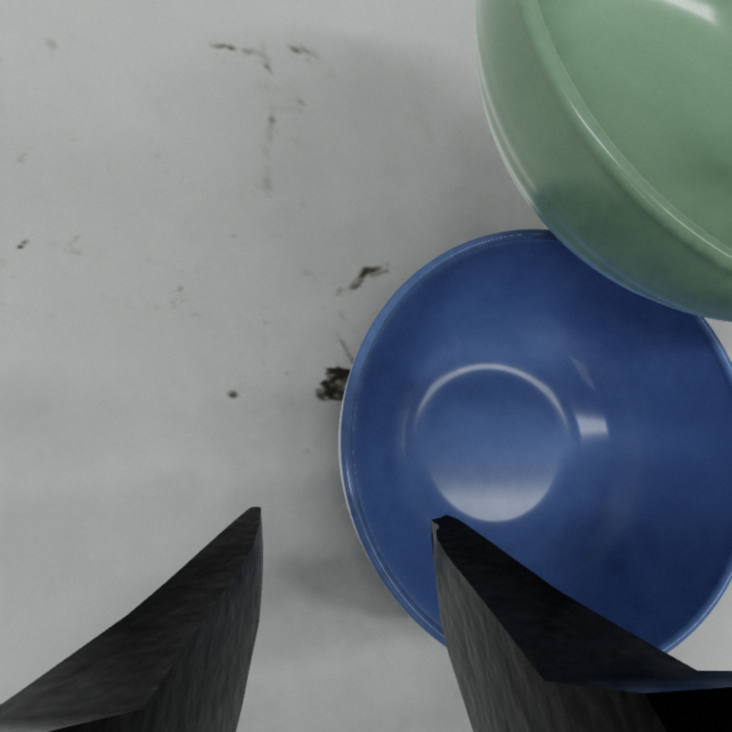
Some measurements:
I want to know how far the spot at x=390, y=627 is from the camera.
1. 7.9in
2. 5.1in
1
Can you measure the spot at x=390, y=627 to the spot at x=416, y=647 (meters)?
0.012m.
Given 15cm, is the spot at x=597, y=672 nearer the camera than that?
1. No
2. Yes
2
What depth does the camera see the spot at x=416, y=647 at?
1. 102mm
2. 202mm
2
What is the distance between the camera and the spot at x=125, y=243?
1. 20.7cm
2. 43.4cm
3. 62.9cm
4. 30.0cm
1
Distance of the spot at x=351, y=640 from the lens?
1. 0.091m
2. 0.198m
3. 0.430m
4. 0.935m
2
